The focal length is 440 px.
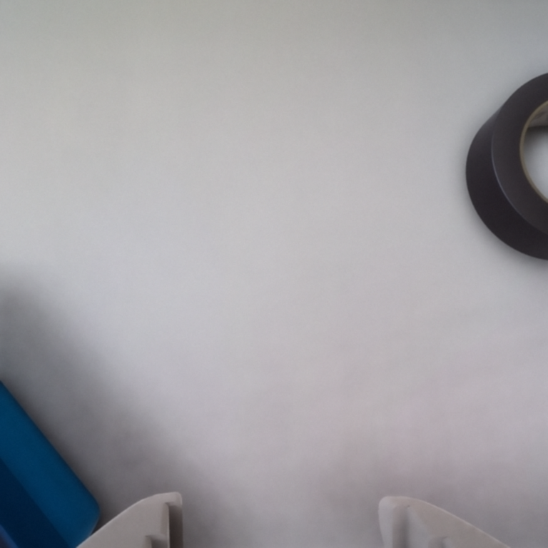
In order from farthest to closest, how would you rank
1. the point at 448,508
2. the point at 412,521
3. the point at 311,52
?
the point at 311,52, the point at 448,508, the point at 412,521

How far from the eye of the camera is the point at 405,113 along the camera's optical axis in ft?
0.519

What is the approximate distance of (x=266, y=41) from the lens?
0.162 metres

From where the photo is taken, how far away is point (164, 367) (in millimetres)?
142

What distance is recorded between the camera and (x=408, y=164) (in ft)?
0.508

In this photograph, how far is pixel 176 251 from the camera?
0.487 feet

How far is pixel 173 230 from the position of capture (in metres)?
0.150

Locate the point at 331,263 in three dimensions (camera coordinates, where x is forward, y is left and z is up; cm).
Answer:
(14.8, -1.9, 0.3)

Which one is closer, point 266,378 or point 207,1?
point 266,378

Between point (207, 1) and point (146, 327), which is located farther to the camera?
point (207, 1)

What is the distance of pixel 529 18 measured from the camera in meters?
0.166

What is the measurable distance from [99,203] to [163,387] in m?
0.065

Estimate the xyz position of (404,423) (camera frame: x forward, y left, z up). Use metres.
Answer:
(0.140, -0.041, -0.047)

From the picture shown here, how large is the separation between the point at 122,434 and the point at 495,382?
120 millimetres

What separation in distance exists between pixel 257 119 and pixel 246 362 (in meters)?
0.084

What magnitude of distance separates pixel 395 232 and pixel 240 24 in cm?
9.5

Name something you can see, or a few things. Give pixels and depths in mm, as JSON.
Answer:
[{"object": "black tape roll", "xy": [496, 147], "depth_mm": 136}]

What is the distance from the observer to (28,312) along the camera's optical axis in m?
0.144
